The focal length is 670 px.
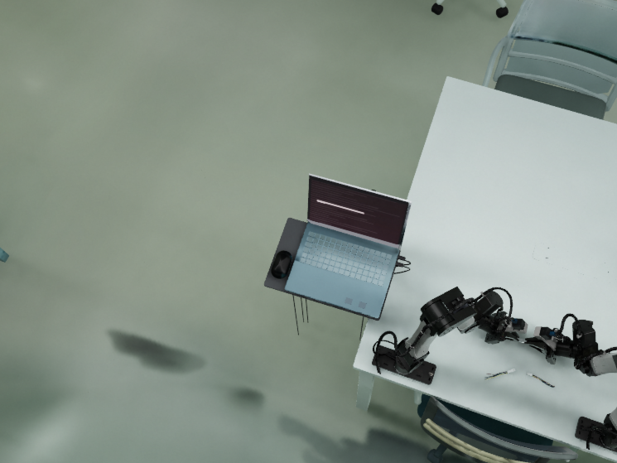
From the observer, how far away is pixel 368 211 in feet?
6.796

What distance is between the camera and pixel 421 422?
91.98 inches

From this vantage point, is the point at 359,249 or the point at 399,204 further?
the point at 359,249

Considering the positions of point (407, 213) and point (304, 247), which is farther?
point (304, 247)

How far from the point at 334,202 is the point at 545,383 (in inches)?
34.77

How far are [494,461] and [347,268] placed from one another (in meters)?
0.814

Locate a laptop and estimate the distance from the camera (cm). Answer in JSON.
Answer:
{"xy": [349, 269], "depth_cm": 215.4}

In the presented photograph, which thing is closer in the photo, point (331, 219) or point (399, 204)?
point (399, 204)

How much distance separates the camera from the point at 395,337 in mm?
2030

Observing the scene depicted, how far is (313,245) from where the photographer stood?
7.186 feet

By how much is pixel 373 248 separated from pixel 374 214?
14.7cm

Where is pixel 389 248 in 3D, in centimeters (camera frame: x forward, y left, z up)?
(217.0, -26.3, -5.6)

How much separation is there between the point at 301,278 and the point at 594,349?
36.21 inches

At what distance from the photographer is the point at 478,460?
2.293m

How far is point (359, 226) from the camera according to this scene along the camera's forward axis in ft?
7.017

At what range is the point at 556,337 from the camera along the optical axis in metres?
2.046

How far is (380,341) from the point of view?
211.9 centimetres

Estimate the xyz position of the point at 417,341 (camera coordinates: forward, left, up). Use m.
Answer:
(1.931, -0.317, -0.318)
